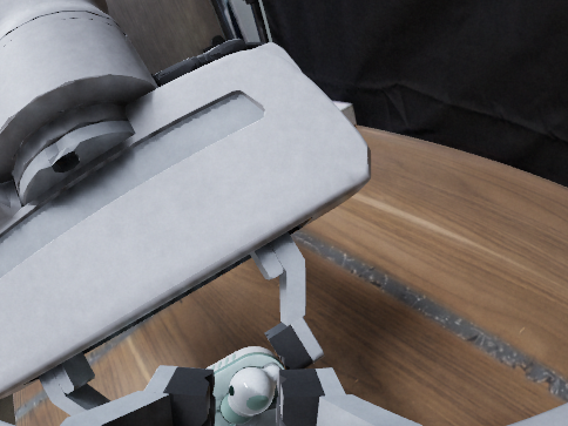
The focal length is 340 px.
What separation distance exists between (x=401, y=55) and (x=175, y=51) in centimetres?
143.4

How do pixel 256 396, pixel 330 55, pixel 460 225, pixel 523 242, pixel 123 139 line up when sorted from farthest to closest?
pixel 330 55 > pixel 460 225 > pixel 523 242 > pixel 123 139 > pixel 256 396

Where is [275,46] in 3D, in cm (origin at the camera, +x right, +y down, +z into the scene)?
(-0.3, -7.8, 14.4)

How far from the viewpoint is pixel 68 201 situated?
4.13 inches

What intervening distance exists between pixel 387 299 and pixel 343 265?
0.07 meters

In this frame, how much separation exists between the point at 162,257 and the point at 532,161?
498 millimetres

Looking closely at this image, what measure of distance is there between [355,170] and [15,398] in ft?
1.70

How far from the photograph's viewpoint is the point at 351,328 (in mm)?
298

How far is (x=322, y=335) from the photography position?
300 mm

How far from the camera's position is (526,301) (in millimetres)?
256

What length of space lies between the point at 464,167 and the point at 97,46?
460 mm

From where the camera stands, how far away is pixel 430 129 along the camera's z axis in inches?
20.48

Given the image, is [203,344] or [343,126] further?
[203,344]

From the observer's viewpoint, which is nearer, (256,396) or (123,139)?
(256,396)

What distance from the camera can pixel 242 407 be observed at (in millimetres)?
90

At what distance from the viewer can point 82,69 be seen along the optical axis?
0.09 m

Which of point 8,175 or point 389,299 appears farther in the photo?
point 389,299

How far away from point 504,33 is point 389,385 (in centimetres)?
44.0

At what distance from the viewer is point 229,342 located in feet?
1.05

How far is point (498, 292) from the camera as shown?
0.899 feet

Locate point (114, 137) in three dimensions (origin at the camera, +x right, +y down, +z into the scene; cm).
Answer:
(-5.9, -2.7, 10.5)

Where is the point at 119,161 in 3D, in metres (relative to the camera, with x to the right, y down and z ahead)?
(-0.059, -0.020, 0.111)

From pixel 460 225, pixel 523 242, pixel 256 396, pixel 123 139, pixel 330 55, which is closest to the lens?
pixel 256 396
